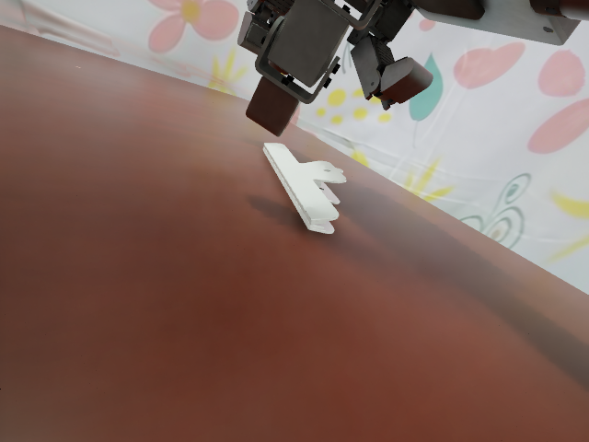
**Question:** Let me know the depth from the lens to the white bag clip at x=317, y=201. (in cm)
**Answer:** It's about 19.9 centimetres away.

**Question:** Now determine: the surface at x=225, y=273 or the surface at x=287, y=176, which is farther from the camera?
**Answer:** The surface at x=287, y=176, by depth.

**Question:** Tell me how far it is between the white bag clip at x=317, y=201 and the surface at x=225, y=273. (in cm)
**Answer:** Roughly 9.5 centimetres.

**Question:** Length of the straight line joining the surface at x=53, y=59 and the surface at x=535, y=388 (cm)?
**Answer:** 44.6 centimetres

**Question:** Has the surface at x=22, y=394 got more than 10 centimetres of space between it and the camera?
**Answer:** No

